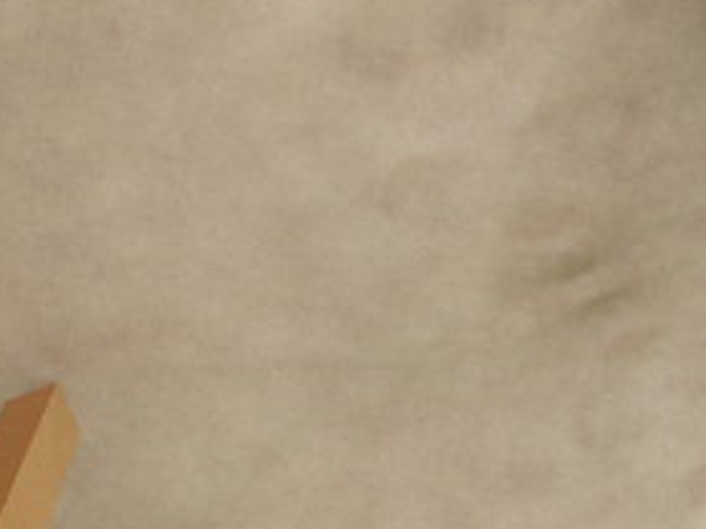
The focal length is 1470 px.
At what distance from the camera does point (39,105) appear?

38.5 inches

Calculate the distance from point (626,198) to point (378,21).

8.2 inches

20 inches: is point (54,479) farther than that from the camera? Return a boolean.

True

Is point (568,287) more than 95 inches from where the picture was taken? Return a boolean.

False

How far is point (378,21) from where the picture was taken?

38.4 inches

